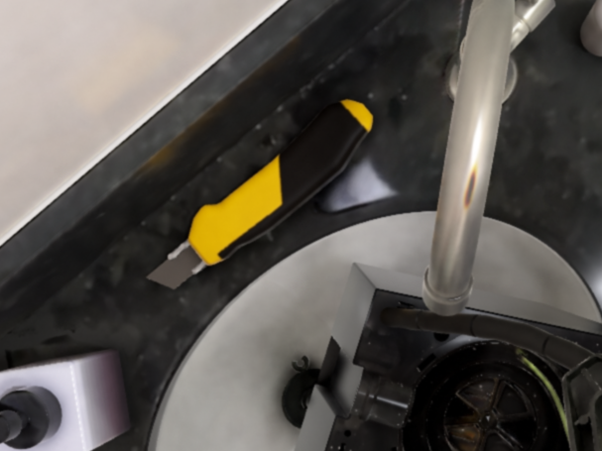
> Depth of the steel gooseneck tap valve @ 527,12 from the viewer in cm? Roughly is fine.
Its depth is about 47 centimeters.
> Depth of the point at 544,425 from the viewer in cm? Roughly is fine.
Its depth is about 49 centimeters.
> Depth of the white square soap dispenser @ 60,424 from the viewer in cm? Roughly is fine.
Its depth is about 49 centimeters.
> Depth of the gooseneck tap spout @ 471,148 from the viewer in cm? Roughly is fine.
Its depth is about 29 centimeters.
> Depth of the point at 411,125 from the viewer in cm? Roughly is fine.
Its depth is about 53 centimeters.
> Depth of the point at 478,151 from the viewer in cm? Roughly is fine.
Its depth is about 29 centimeters.
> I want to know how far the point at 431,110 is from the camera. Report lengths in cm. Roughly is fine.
About 53 centimeters.
